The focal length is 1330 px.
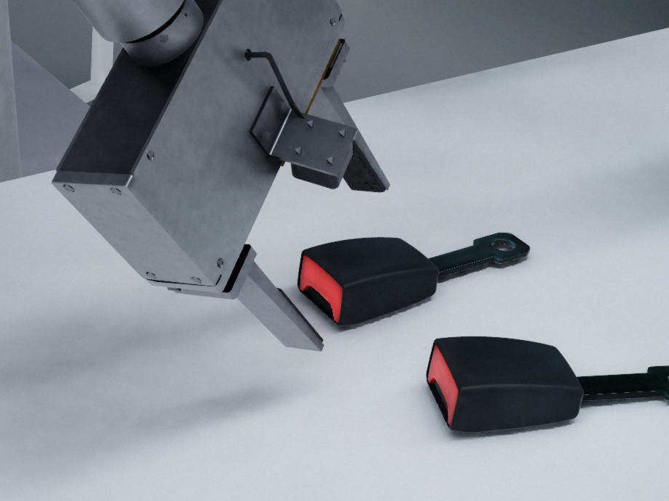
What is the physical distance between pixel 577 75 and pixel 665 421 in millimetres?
469

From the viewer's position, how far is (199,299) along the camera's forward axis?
0.793 m

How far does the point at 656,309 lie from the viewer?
81.0 centimetres

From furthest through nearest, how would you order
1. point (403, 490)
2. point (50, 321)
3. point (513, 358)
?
point (50, 321) > point (513, 358) > point (403, 490)

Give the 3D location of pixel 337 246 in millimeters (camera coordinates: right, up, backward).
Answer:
(2, 2, -792)

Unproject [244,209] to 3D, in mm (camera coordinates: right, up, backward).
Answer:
(-42, 19, -609)

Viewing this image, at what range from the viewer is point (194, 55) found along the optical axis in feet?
1.875

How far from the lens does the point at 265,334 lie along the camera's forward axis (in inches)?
30.15

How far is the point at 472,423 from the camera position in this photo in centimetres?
68.7

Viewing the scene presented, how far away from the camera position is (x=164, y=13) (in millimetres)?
555

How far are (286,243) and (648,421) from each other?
0.264m

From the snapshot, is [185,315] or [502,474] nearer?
[502,474]

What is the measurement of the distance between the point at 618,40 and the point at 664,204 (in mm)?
308

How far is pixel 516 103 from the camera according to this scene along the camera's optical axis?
1.063 meters

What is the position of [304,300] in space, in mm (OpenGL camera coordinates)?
(-18, -30, -799)

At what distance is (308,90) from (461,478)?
209 mm

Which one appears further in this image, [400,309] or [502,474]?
[400,309]

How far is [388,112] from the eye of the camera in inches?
40.78

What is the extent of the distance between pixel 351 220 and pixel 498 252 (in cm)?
10.4

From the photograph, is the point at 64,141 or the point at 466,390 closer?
the point at 466,390

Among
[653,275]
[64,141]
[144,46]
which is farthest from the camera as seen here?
[64,141]

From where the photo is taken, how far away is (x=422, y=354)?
75.7cm

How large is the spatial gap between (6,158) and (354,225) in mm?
321
